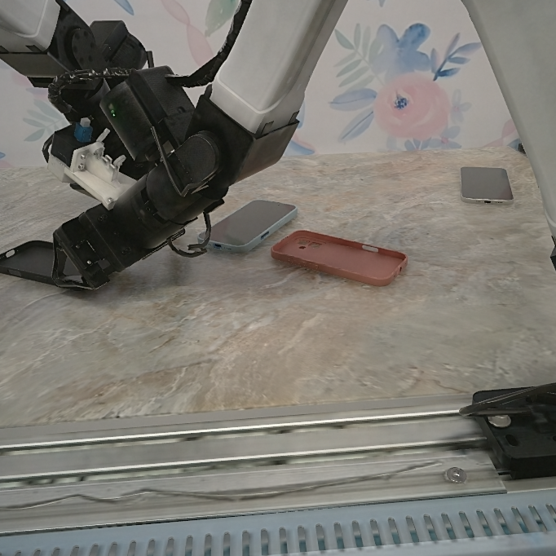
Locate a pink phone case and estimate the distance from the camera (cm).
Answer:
[341,257], 66.9 cm

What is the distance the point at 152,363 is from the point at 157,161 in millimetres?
191

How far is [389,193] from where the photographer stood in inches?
34.25

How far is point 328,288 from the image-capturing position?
0.611 meters

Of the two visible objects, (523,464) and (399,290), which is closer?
(523,464)

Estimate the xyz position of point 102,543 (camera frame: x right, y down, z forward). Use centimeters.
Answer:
(-10.3, 15.6, 34.3)

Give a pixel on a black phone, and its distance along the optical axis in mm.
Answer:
(484, 179), 882 mm

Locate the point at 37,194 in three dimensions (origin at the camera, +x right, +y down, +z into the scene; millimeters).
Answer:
(-380, -132, 916)

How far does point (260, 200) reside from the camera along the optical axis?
822 mm

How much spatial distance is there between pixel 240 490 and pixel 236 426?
0.206 feet

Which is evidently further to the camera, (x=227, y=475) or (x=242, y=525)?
(x=227, y=475)

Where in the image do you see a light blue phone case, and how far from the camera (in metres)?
(242, 248), 0.689 metres

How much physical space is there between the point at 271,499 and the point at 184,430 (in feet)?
0.307

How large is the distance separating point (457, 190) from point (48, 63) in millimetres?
590

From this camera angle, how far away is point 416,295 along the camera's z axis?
59.1cm

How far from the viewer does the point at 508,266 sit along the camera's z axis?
0.643 meters

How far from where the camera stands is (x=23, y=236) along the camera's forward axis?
767 millimetres

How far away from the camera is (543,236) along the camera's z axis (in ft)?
2.337

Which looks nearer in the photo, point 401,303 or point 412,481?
point 412,481

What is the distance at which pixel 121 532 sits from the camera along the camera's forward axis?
34.9cm
